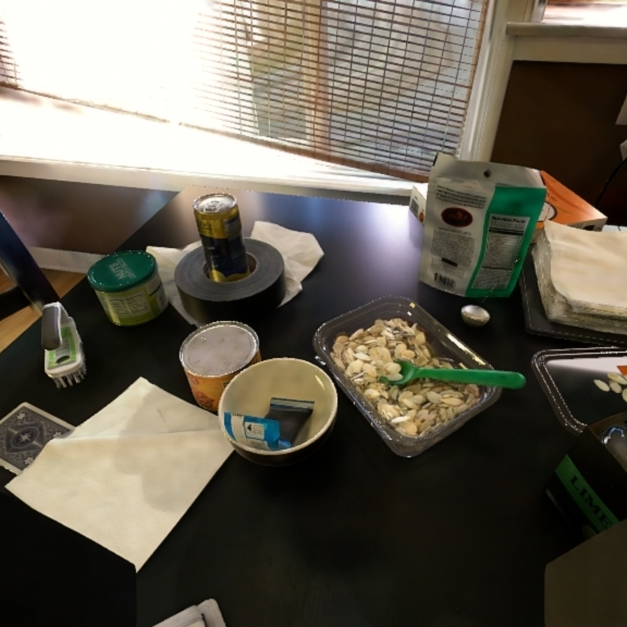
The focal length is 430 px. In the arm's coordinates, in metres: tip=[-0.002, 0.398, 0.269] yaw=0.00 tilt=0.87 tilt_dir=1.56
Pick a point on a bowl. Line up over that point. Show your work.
Bowl: at (286, 375)
Where the gripper would land: below the image
Offset right in the image ≈ -0.059 m
Offset up in the image ≈ 0.280 m
Image right, in the arm's axes = (cos(yaw), sin(yaw)) = (cos(0.00), sin(0.00)) = (1.000, 0.000)
Image up, in the arm's axes = (-sin(yaw), cos(yaw)) = (0.000, 1.000)
Move = offset right * image right + offset up * image up = -0.059 * (1.000, 0.000) + 0.280 * (0.000, 1.000) = (-0.059, 0.280) m
Target = tip + move = (-0.002, 0.398) + (-0.059, 0.280) = (-0.061, 0.678) m
Distance to move = sqrt((-0.059)^2 + 0.280^2) = 0.286 m
Lined up before moving (within 0.02 m)? 0.286 >= 0.02, so no
